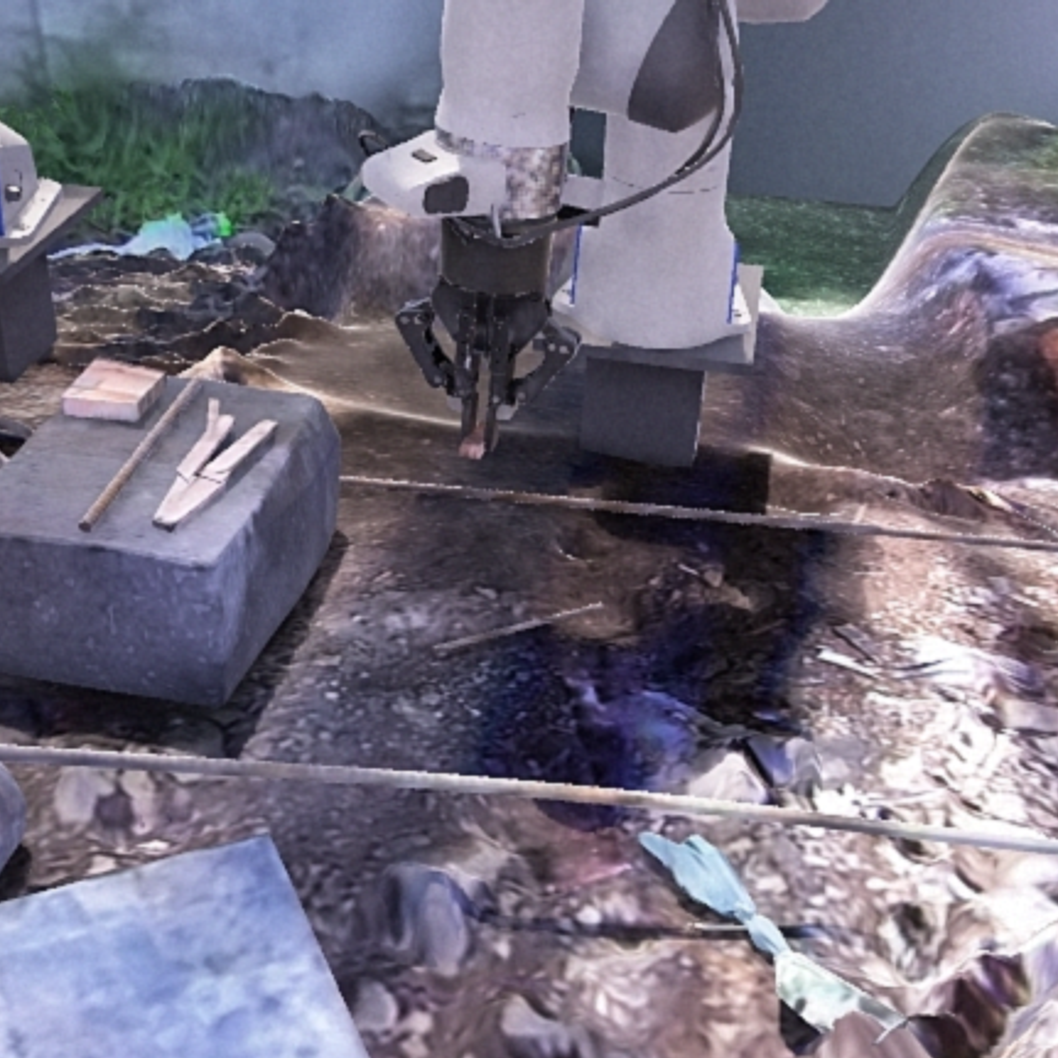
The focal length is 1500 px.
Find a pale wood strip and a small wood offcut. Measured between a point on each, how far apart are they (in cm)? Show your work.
Pale wood strip: pixel (187, 487), depth ≈ 101.8 cm
Small wood offcut: pixel (128, 389), depth ≈ 111.3 cm
Difference across the image ≈ 10.6 cm
Depth difference = 111.3 - 101.8 = 9.5 cm
Total distance = sqrt(difference across the image^2 + depth difference^2) = sqrt(10.6^2 + 9.5^2) = 14.2 cm
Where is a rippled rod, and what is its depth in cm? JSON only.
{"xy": [111, 497], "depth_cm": 99.4}
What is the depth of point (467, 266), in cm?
99.2
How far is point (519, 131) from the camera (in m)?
0.939
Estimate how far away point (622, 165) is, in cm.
129.0
